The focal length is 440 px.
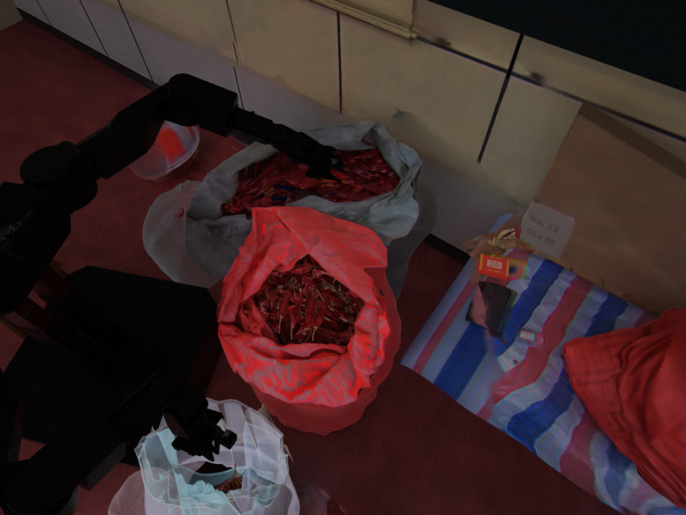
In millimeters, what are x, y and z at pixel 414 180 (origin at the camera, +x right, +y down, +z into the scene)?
(212, -228, 1312)

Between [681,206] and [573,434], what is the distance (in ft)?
2.000

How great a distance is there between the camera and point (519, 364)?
123.1cm

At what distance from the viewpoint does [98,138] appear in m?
1.037

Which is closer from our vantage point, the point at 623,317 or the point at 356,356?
the point at 356,356

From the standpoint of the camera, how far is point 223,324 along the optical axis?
1188 millimetres

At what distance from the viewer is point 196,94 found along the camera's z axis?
1112 mm

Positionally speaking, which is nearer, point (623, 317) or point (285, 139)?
point (285, 139)

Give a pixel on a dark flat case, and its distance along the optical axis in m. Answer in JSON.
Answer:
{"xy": [497, 300], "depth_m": 1.323}

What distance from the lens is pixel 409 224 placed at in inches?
48.56

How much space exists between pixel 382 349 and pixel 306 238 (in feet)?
1.094

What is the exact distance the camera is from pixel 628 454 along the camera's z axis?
96.5 cm

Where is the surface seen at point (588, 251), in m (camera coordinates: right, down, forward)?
(0.679, -0.016, 1.221)

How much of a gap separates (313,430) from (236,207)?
786 mm

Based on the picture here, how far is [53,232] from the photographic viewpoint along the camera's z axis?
964mm

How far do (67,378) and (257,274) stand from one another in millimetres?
780

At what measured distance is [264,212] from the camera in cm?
120.8

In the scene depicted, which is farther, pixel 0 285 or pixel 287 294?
pixel 287 294

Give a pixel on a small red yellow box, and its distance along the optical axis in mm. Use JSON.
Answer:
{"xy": [496, 263], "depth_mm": 1367}
